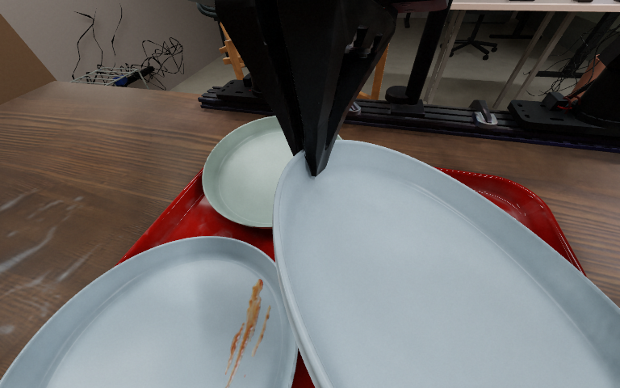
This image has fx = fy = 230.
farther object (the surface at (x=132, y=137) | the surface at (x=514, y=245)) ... surface at (x=132, y=137)
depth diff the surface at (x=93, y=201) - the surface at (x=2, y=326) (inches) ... 3.8
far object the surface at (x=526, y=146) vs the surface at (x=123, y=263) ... surface at (x=526, y=146)
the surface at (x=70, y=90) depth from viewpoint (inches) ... 21.6
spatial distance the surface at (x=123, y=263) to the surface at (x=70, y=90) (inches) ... 24.7
